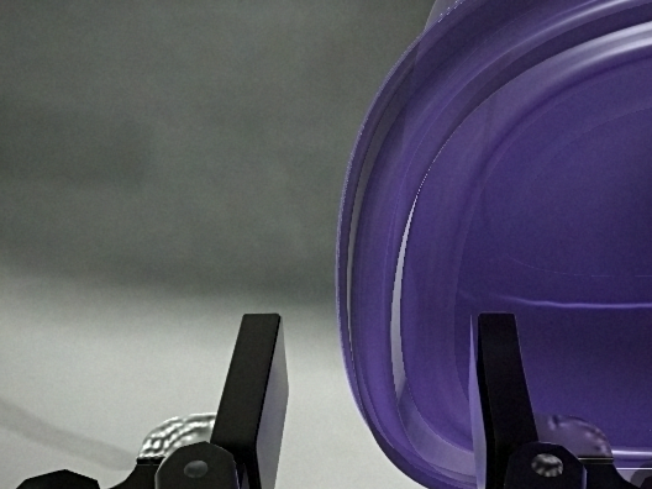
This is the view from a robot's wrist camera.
<question>find the forward offset of the spot at pixel (232, 340) from the fingertips along the gripper's axis
(Unit: centimetres)</question>
<answer>About 8.3 centimeters.</answer>
<question>Which way, and how far, should the hand shift sideways to be centered on the spot at pixel (48, 383)? (Unit: centimetres)</question>
<answer>11.5 centimeters left.</answer>
<question>In which lateral direction, left or right, does the spot at pixel (232, 340) sit relative to the gripper?</question>
<answer>Left.</answer>
<question>The spot at pixel (33, 346) sits on which side of the fingers, left or right?</question>
<answer>Left.</answer>
<question>The spot at pixel (48, 383): still ahead of the fingertips after they advance 5 centimeters in the direction they face? Yes or no?</question>
<answer>Yes.</answer>
